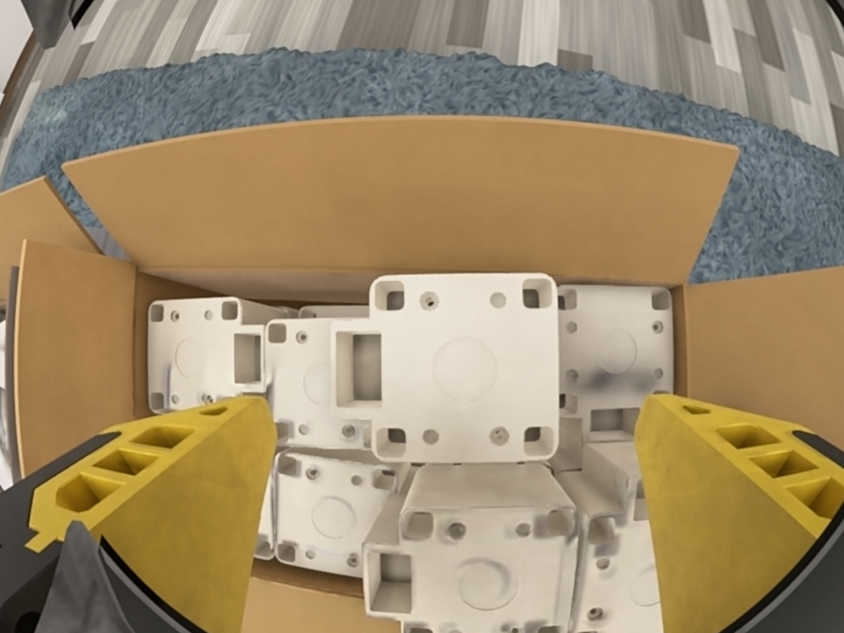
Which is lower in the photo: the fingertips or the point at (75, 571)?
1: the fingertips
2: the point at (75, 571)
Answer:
2
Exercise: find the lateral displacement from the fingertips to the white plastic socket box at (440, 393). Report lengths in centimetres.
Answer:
0.4 cm to the left
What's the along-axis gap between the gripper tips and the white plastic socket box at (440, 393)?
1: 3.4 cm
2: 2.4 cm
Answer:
1
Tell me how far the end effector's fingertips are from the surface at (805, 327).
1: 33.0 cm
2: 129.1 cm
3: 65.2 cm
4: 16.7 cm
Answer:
4
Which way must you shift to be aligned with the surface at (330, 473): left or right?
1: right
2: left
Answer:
2
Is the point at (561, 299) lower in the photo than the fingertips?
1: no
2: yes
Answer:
1
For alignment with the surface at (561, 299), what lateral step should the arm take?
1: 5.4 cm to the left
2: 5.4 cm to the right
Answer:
2
